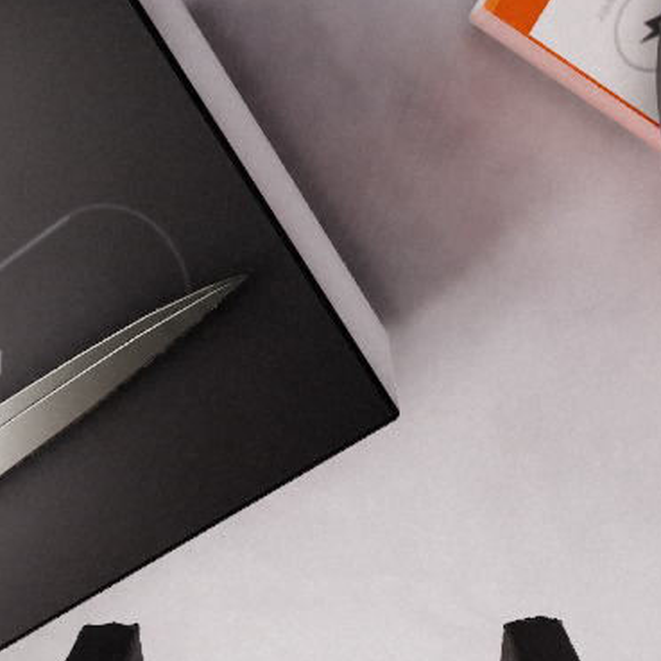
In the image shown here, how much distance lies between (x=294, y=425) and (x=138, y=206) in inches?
1.87

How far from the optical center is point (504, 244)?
8.51 inches

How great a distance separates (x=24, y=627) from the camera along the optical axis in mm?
157

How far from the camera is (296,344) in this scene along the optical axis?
143mm

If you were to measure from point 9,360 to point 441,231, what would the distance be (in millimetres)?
119

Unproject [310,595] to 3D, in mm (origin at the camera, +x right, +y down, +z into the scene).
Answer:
(-6, 86, 240)

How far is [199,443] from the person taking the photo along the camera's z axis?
0.483 ft

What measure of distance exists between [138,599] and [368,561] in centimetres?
7.6

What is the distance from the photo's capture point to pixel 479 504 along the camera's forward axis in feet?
0.76

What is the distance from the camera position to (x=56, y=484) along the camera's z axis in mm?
150

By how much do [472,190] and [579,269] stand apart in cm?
3.7

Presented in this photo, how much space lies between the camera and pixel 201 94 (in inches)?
5.51

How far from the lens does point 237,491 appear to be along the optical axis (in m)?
0.15

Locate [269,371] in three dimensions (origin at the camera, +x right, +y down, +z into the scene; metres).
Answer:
(-0.011, 0.008, 0.144)

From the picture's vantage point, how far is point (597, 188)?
21.3cm

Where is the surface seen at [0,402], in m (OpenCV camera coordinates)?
(-0.061, 0.014, 0.142)
